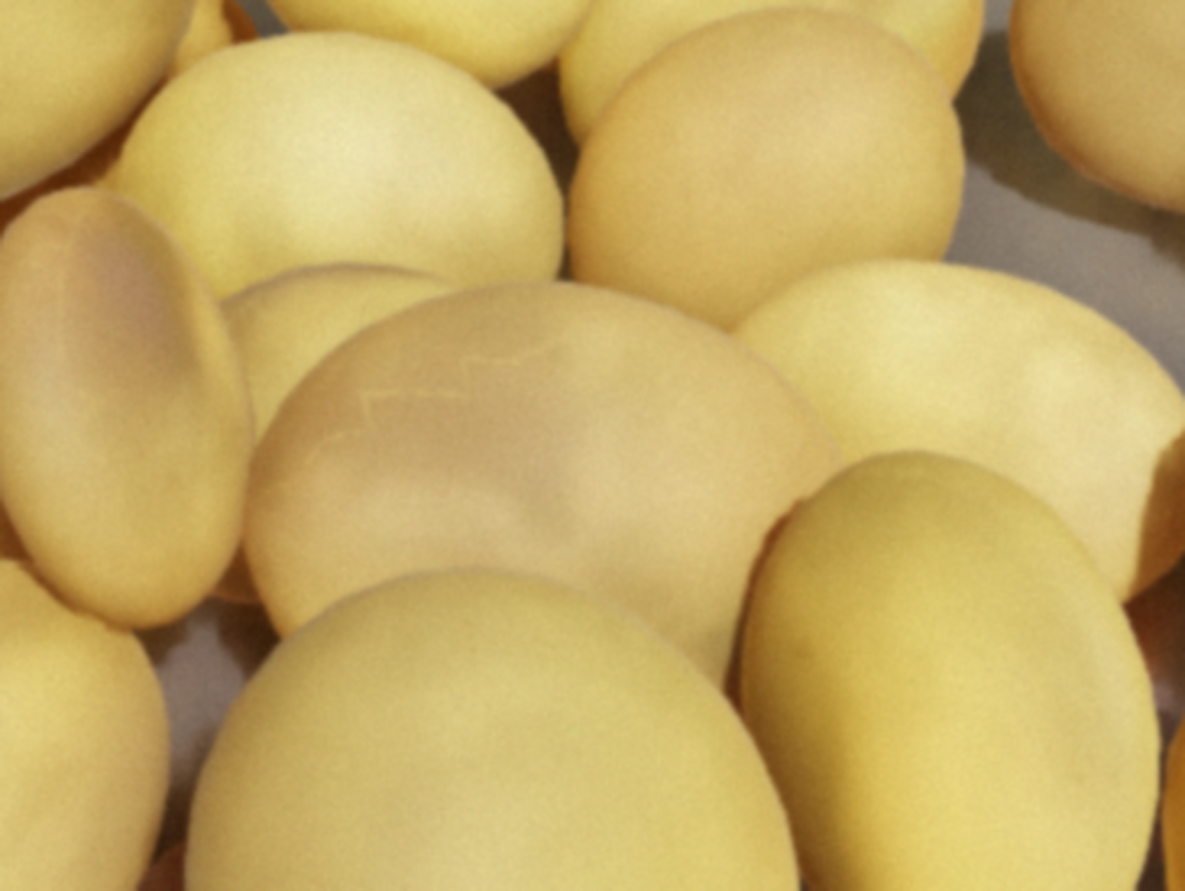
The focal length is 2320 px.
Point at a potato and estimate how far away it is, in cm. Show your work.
Location: (53, 361)
Edge pixels: (43, 197), (182, 614)
Apparent size = sqrt((182 - 43)^2 + (614 - 197)^2) = 440 px
Real size: about 3.3 cm
Distance from the camera = focal length * real size / apparent size = 2320 * 3.3 / 440 = 17.4 cm
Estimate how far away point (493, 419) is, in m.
0.174
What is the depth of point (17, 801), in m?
0.160
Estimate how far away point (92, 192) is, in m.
0.177
